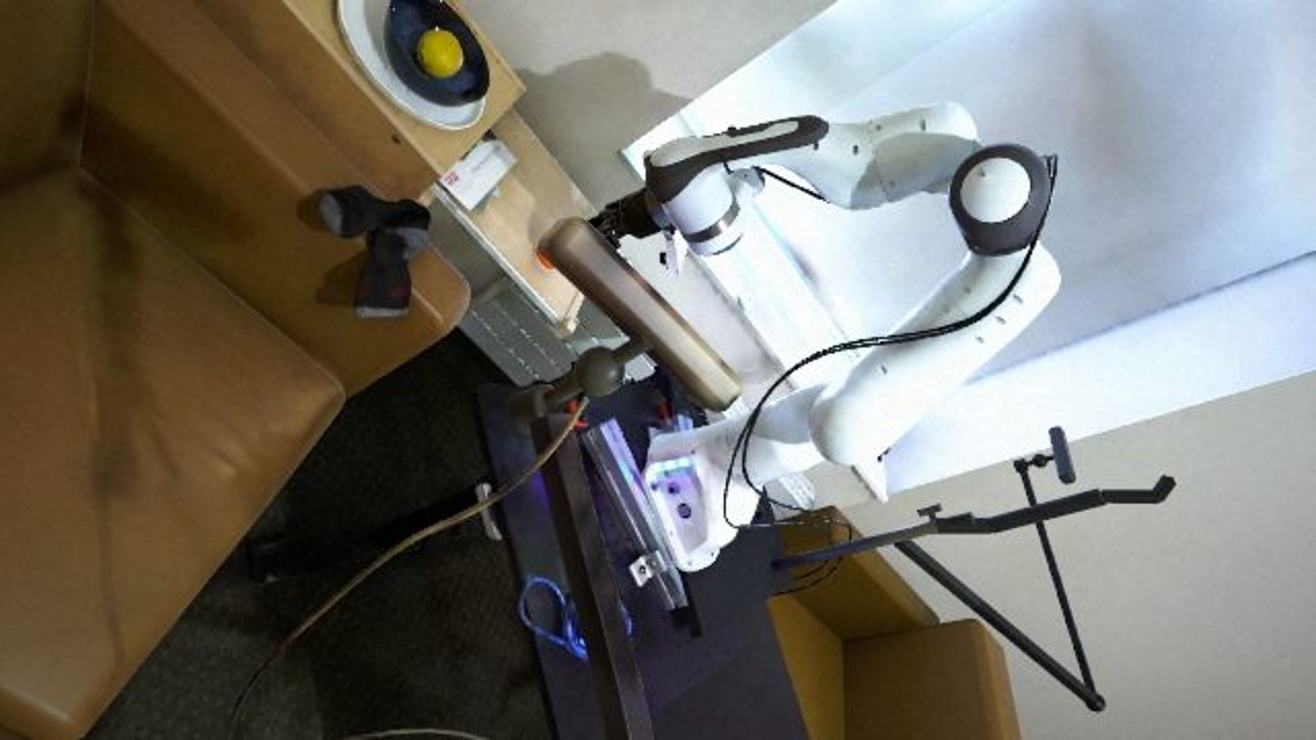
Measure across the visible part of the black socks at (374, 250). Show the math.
Real size ≈ 16.2 cm
Opposite edges: (374, 197), (374, 316)
Size in the image = 316 - 197 = 119 px
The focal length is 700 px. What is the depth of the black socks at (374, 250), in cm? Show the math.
Distance from the camera = focal length · real size / size in the image = 700 · 16.2 / 119 = 95.3 cm
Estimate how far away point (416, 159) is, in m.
1.066
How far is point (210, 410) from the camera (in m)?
0.941
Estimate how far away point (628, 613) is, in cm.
102.9
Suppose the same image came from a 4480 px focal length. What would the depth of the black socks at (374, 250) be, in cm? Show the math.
Distance from the camera = focal length · real size / size in the image = 4480 · 16.2 / 119 = 609.9 cm
